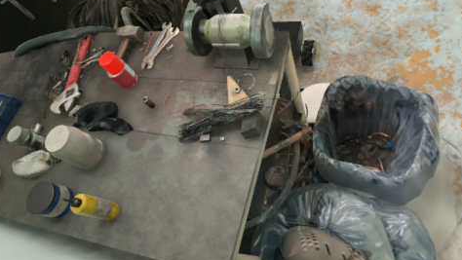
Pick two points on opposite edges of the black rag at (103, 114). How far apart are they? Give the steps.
Real size ≈ 10.3 cm
Edges: (101, 130), (105, 101)
Size in pixels = sqrt((105 - 101)^2 + (130 - 101)^2) = 29 px
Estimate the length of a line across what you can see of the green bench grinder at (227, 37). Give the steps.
Real size ≈ 26.5 cm
Edges: (185, 40), (276, 35)
Size in pixels = sqrt((276 - 185)^2 + (40 - 35)^2) = 91 px
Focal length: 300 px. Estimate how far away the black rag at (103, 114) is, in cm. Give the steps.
Depth = focal length * real size / size in pixels = 300 * 10.3 / 29 = 106.6 cm
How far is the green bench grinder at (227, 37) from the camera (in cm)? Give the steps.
Depth = focal length * real size / size in pixels = 300 * 26.5 / 91 = 87.4 cm
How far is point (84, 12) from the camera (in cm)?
190.3
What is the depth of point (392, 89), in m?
1.21
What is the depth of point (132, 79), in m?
1.03
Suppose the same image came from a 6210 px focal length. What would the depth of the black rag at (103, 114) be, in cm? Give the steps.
Depth = focal length * real size / size in pixels = 6210 * 10.3 / 29 = 2205.6 cm
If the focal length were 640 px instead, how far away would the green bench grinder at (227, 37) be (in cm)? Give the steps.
Depth = focal length * real size / size in pixels = 640 * 26.5 / 91 = 186.4 cm
